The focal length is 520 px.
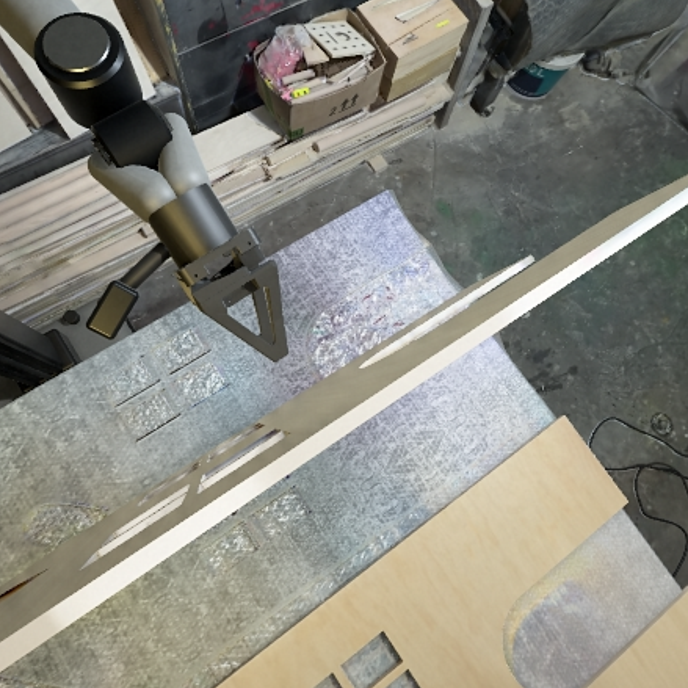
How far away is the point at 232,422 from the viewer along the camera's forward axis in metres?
0.966

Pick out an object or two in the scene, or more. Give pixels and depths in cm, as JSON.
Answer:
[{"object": "brown cardboard box", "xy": [362, 91], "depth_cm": 148.2}, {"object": "light tan box", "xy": [403, 60], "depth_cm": 144.3}, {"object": "house shaped plywood panel", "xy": [265, 467], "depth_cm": 35.4}]

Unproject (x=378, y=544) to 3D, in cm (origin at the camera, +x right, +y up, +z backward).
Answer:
(6.3, -36.8, -94.8)

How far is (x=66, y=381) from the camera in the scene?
3.089ft

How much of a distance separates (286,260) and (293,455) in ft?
2.438

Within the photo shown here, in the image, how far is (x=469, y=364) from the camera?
1051 mm

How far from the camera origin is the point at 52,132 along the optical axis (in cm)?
125.8

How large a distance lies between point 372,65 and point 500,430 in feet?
3.600

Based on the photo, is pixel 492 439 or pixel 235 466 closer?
pixel 235 466

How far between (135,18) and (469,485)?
4.172 feet

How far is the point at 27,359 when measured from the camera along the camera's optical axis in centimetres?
122.0

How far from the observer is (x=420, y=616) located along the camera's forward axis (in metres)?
0.914

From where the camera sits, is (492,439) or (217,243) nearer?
(217,243)

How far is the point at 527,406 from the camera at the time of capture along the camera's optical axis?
1045 mm

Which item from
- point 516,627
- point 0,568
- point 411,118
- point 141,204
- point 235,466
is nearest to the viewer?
point 141,204

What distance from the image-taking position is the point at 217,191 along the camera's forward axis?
5.121 ft

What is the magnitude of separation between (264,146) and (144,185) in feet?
3.968

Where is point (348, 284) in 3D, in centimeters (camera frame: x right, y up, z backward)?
(0.9, 12.2, -106.1)
